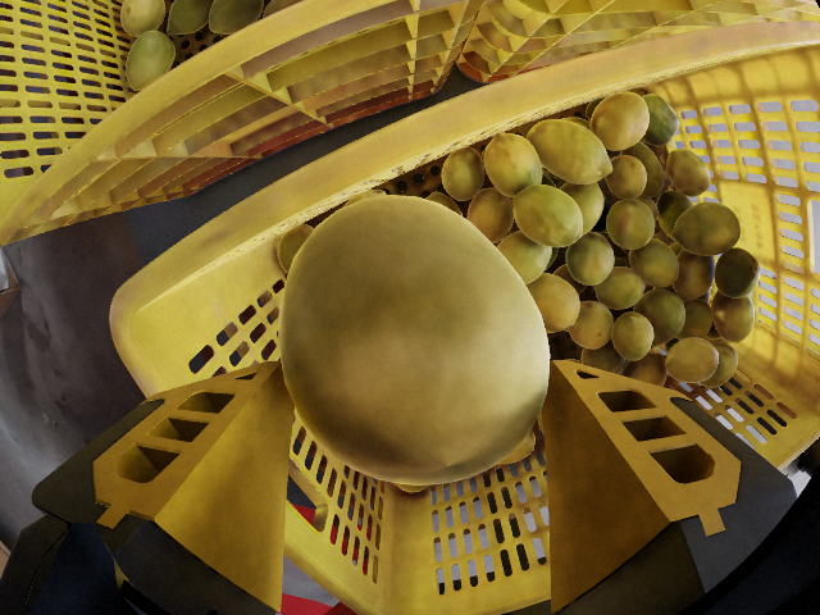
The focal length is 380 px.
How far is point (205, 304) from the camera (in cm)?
23.2
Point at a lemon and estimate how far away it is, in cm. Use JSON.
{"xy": [537, 219], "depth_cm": 28.3}
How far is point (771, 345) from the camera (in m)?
0.287
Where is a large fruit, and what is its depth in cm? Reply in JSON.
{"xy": [383, 317], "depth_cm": 6.8}
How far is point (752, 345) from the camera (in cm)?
32.1
